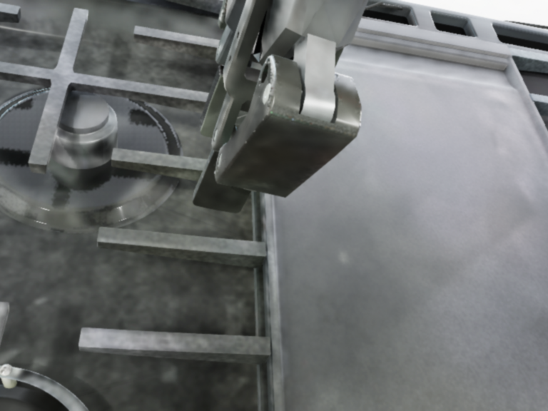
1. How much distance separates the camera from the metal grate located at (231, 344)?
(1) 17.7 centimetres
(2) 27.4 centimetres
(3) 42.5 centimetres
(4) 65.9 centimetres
2
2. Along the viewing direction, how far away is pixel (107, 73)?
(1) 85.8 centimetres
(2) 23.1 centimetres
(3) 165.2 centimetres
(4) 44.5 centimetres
4
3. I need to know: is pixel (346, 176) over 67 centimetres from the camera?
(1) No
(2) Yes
1
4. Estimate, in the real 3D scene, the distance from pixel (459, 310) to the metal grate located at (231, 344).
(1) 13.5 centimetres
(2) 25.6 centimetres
1
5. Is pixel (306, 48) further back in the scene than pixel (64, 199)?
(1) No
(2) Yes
1
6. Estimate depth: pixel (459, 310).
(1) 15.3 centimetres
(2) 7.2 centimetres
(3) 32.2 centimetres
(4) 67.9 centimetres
3
